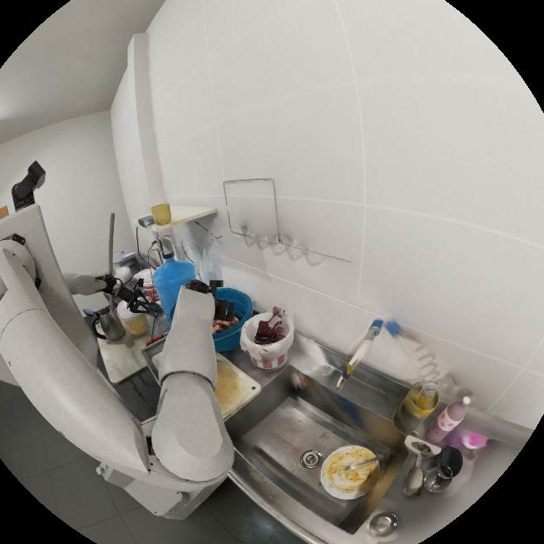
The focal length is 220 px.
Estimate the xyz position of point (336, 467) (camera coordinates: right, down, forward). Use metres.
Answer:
(0.272, 0.777, 0.622)

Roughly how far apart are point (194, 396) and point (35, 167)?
1.924ft

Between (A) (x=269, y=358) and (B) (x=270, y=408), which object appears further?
(B) (x=270, y=408)

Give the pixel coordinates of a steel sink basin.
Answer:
(330, 423)

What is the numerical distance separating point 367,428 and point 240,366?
1.953ft

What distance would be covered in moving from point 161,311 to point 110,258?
0.595 m

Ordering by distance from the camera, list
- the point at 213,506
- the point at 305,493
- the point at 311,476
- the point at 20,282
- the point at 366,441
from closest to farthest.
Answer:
the point at 20,282 → the point at 305,493 → the point at 311,476 → the point at 366,441 → the point at 213,506

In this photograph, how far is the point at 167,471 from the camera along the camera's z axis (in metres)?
0.158

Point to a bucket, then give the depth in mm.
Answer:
(264, 354), 770 mm

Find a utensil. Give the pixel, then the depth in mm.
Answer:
[418, 457], 414 mm

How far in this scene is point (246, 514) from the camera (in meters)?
0.754

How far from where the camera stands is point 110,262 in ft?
4.577

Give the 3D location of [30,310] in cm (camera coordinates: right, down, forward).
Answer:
(-33.0, 5.8, 17.2)

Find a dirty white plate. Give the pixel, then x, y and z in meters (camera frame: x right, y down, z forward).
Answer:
(332, 469), at (0.255, 0.781, 0.618)

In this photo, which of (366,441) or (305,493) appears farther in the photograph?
(366,441)

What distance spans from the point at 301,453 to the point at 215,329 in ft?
2.266

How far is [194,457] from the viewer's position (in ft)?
0.570

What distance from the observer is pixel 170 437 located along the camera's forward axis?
0.605 feet

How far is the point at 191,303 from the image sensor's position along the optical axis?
47.0cm

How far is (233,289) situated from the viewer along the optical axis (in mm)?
1165

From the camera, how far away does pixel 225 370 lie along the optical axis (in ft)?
2.785
